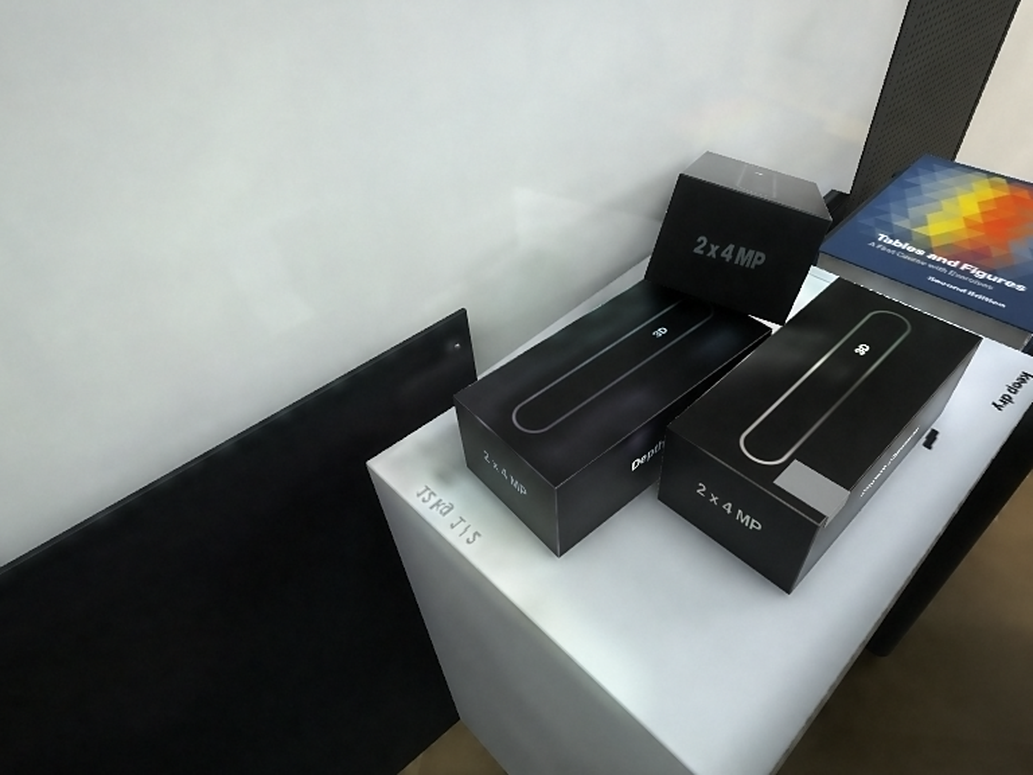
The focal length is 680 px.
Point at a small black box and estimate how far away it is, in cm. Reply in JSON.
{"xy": [717, 213], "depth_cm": 45.0}
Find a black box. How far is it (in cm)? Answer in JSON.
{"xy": [775, 412], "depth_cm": 41.0}
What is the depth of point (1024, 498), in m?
1.063
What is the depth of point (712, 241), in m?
0.457
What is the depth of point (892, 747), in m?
0.833
